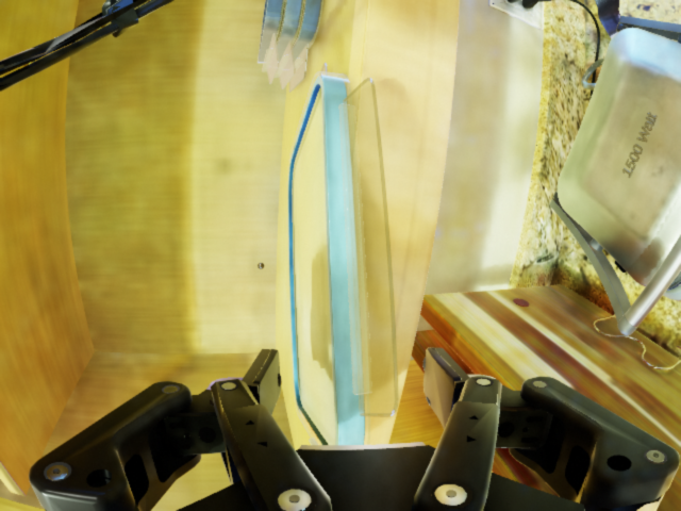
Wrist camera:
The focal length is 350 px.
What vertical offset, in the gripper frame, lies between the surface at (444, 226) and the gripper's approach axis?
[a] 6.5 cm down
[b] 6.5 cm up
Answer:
b
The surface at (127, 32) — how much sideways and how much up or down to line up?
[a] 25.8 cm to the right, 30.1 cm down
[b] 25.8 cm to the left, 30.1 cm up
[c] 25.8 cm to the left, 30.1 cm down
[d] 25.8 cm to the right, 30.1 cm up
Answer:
b
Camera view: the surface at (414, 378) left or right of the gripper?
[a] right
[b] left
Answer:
a
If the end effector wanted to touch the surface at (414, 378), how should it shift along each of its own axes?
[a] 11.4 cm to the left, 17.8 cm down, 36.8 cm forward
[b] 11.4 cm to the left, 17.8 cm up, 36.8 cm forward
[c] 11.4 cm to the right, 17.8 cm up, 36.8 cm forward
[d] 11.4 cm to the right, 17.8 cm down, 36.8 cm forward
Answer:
d
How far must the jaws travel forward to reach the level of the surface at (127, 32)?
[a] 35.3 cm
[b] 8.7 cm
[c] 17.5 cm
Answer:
c
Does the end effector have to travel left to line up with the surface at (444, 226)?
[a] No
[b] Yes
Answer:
a
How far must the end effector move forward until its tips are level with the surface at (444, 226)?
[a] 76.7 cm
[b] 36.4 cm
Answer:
b
